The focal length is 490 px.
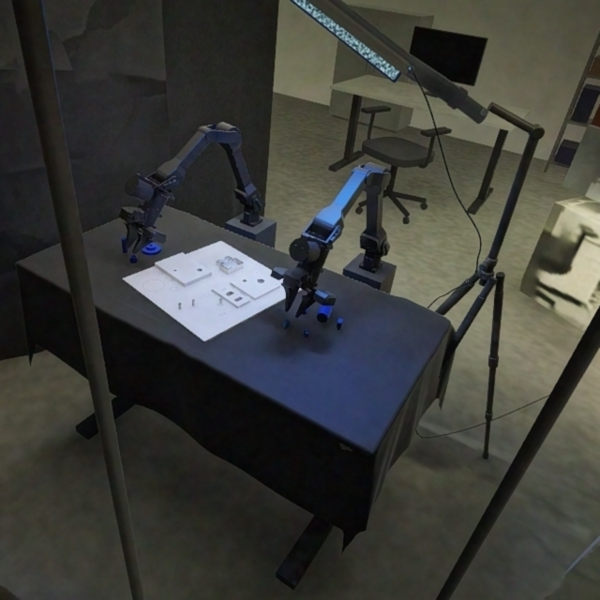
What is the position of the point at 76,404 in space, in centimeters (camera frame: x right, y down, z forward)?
(-91.4, 42.7, 201.0)

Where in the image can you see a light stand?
(442,87)

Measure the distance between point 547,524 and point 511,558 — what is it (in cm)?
22.3

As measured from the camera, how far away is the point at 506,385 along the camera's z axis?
2.367 m

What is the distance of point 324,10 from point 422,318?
2.782 feet

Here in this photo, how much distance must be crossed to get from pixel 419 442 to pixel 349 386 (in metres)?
0.988

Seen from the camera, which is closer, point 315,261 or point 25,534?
point 315,261

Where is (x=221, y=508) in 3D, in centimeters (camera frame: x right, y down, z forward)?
(-27.1, 72.3, 170.3)

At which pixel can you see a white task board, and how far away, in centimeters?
(203, 277), 150.1 centimeters

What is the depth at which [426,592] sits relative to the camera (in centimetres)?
154.4

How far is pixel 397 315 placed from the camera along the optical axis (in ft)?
4.799

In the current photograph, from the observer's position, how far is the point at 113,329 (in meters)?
1.348

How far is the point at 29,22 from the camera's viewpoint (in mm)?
270

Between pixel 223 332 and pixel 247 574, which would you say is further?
pixel 247 574

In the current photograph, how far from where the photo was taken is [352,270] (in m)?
1.653

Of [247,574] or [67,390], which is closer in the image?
[247,574]

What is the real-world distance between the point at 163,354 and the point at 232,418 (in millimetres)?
248

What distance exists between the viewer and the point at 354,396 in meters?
1.174

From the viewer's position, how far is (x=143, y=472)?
1.785m
